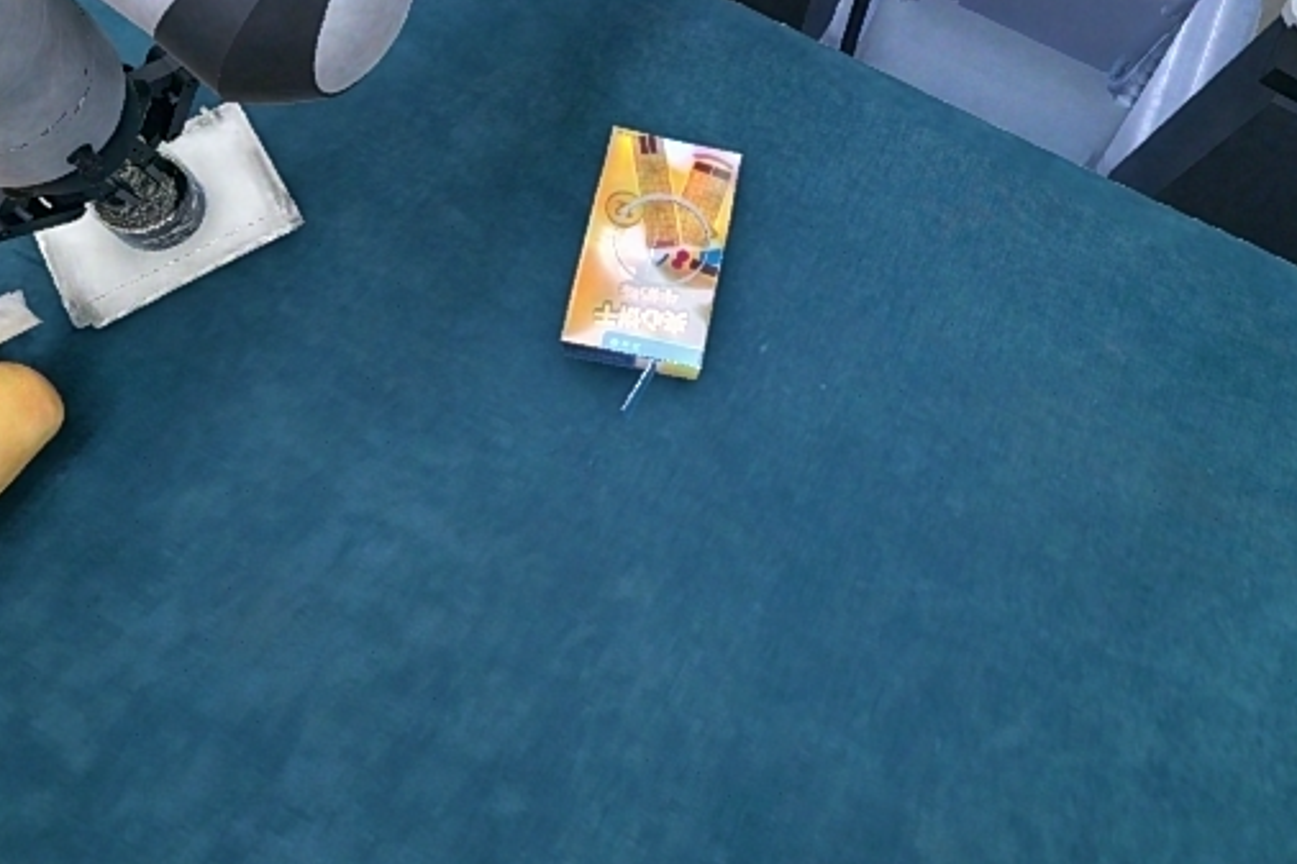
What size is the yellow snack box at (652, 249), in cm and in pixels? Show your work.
Real span ≈ 15.1 cm
Edge pixels: (627, 366), (677, 141)
Span in the image = √((677 - 627)² + (366 - 141)²) = 230 px
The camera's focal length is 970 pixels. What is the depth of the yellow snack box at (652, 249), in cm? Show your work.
Distance from the camera = focal length × real span / span in the image = 970 × 15.1 / 230 = 63.7 cm
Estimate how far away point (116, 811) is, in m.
0.508
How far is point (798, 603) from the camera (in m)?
0.573
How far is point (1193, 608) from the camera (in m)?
0.594
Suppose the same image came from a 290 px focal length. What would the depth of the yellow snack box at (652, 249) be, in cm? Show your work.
Distance from the camera = focal length × real span / span in the image = 290 × 15.1 / 230 = 19.0 cm
